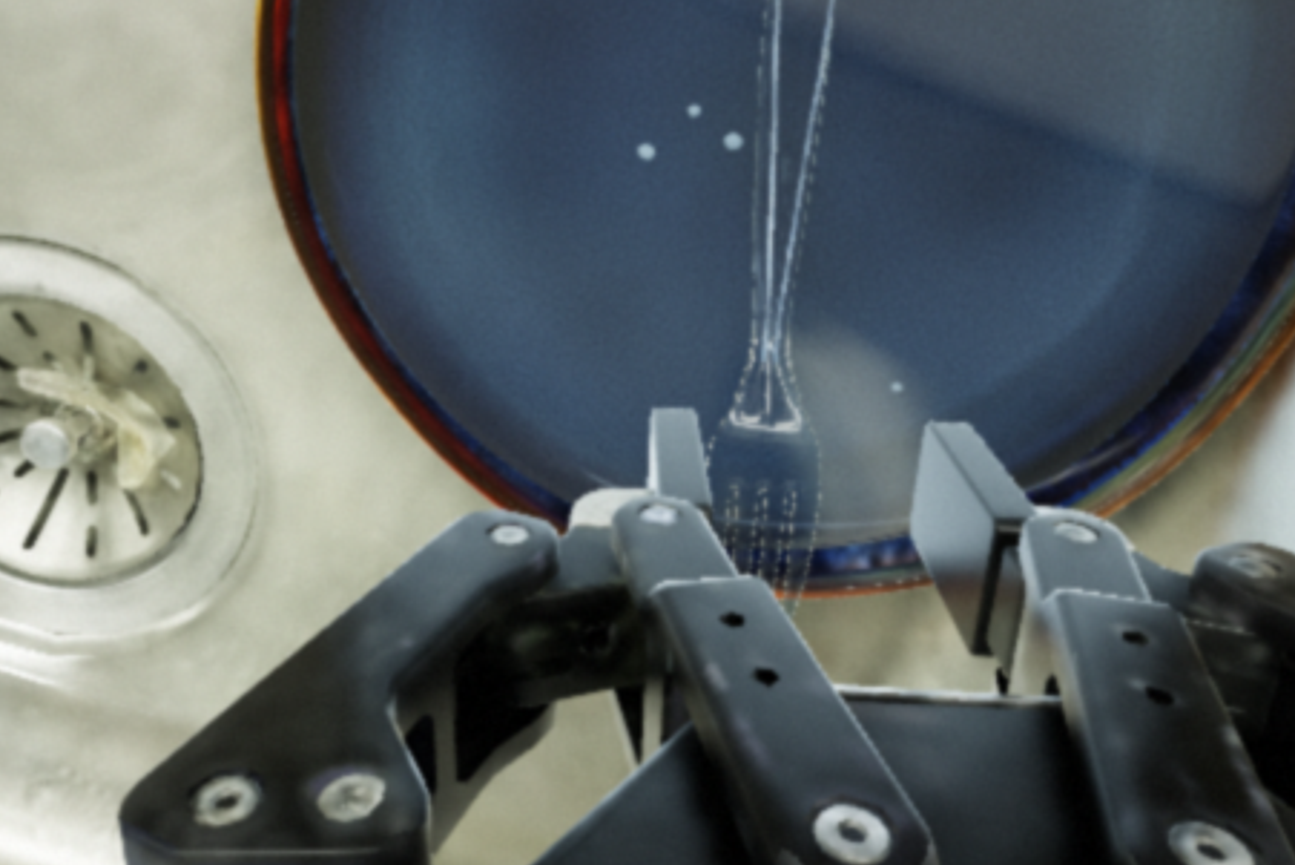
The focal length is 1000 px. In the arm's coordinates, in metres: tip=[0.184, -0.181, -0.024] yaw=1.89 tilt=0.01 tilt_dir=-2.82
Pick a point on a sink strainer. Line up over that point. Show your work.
Sink strainer: at (81, 481)
Spot straight below the gripper: (768, 377)
Offset right in the picture ≈ -0.188 m
Offset up in the picture ≈ -0.060 m
Picture right, in the arm's axes = (cos(yaw), sin(yaw)) = (cos(1.89), sin(1.89)) = (-0.314, 0.949)
Picture up, in the arm's axes = (-sin(yaw), cos(yaw)) = (-0.949, -0.314)
Move = offset right · picture right + offset up · picture up = -0.188 · (-0.314, 0.949) + (-0.060) · (-0.949, -0.314) = (0.116, -0.160) m
Target = tip + move = (0.184, -0.181) + (0.116, -0.160) = (0.300, -0.341) m
Distance to move = √(0.116² + (-0.160)²) = 0.198 m
Lined up before the move (within 0.02 m)? 0.198 ≥ 0.02, so no
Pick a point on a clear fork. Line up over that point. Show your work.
Clear fork: at (776, 455)
Spot straight below the gripper: (768, 377)
Offset right in the picture ≈ 0.002 m
Offset up in the picture ≈ -0.015 m
Picture right, in the arm's axes = (cos(yaw), sin(yaw)) = (cos(1.89), sin(1.89)) = (-0.314, 0.949)
Picture up, in the arm's axes = (-sin(yaw), cos(yaw)) = (-0.949, -0.314)
Move = offset right · picture right + offset up · picture up = 0.002 · (-0.314, 0.949) + (-0.015) · (-0.949, -0.314) = (0.014, 0.007) m
Target = tip + move = (0.184, -0.181) + (0.014, 0.007) = (0.198, -0.174) m
Distance to move = √(0.014² + 0.007²) = 0.016 m
Lined up before the move (within 0.02 m)? 0.016 < 0.02, so yes
